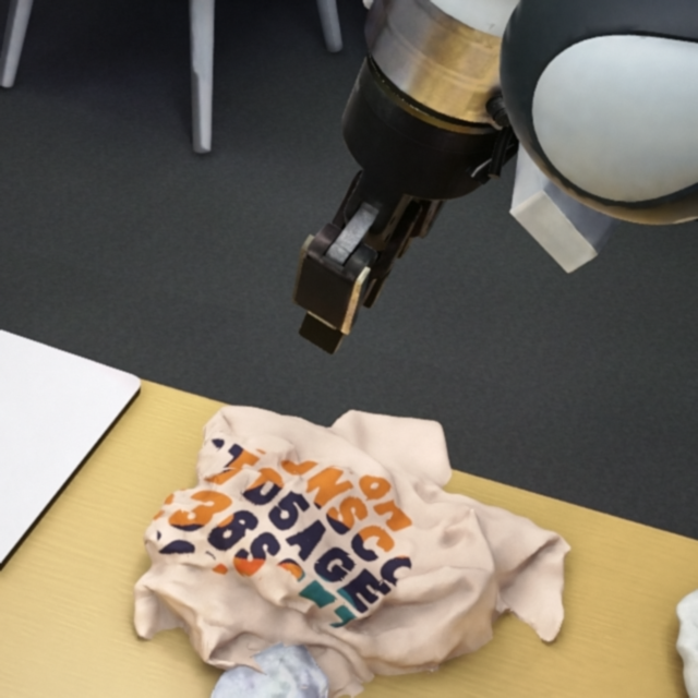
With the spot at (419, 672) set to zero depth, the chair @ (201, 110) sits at 64 inches.
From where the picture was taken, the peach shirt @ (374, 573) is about 36 inches away.
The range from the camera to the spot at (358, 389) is 85 inches.
